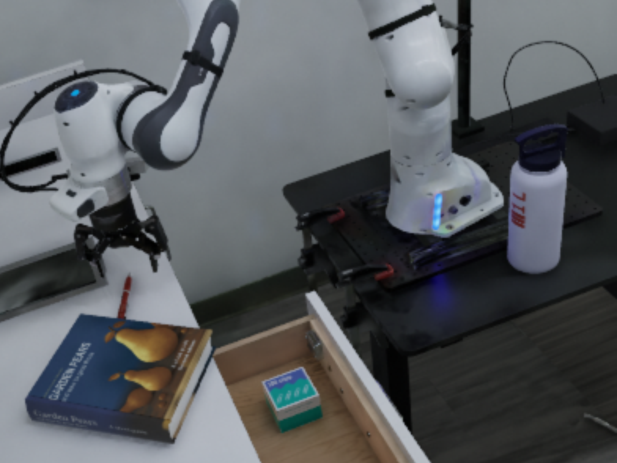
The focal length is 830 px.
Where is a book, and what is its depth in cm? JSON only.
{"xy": [145, 369], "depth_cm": 125.3}
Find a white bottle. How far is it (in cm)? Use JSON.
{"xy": [537, 214], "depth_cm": 140.2}
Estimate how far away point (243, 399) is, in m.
1.436
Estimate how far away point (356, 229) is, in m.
1.665
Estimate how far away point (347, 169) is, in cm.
185.8
